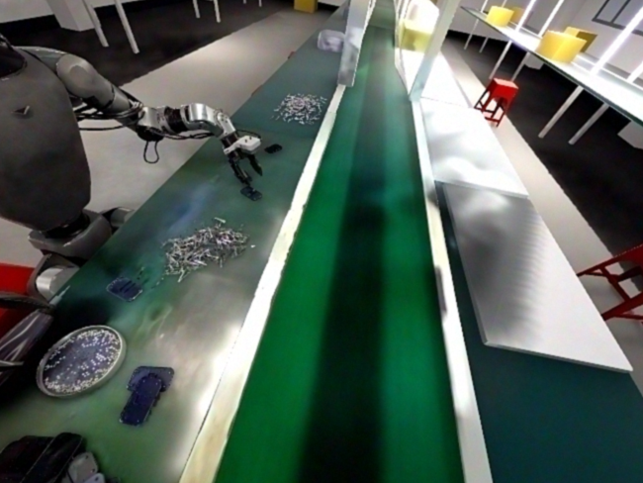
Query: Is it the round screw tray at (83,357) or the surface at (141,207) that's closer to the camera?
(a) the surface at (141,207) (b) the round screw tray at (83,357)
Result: b
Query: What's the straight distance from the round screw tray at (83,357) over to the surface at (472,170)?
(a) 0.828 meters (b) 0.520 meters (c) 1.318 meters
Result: c
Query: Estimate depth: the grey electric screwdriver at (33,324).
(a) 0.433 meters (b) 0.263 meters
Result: a
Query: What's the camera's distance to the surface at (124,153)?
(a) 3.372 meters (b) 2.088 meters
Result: b
